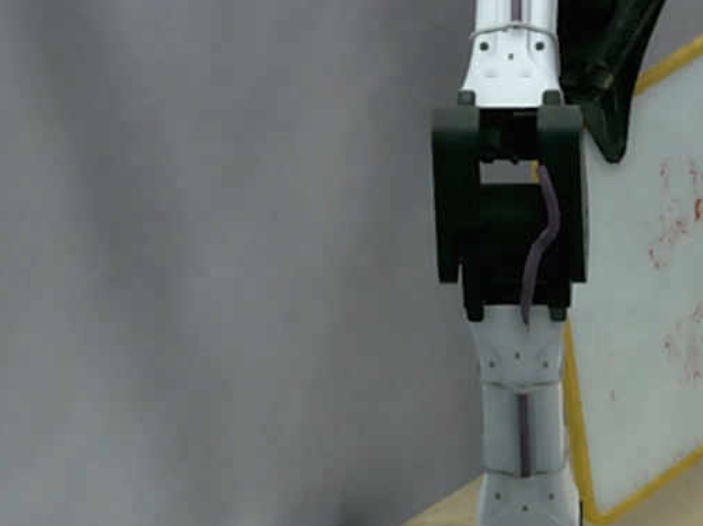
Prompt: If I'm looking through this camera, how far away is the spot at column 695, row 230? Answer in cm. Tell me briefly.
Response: Somewhere near 366 cm.

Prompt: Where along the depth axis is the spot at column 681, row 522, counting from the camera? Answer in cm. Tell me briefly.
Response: The spot at column 681, row 522 sits about 374 cm away.

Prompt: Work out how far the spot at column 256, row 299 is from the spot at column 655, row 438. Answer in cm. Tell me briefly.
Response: About 30 cm, straight-line.

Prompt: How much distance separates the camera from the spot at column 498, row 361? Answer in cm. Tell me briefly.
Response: 334 cm from the camera.

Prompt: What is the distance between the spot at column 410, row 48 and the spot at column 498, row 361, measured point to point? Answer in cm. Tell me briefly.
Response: Best guess: 37 cm.

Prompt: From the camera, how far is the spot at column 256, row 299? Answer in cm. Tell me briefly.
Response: Looks like 360 cm.

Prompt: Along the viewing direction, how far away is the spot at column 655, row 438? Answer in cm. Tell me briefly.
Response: Its depth is about 367 cm.

